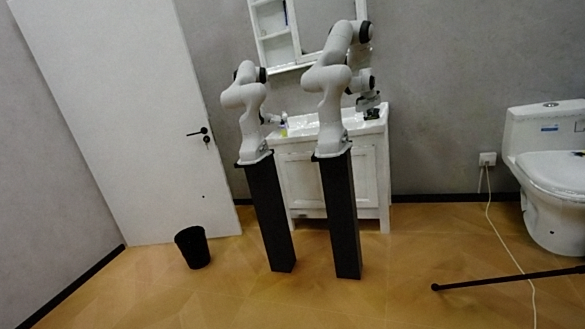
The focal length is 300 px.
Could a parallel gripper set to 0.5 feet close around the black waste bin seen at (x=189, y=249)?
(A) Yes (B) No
(B)

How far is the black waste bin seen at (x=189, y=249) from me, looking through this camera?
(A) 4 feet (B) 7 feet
(B)

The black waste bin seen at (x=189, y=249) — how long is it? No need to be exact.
1 foot

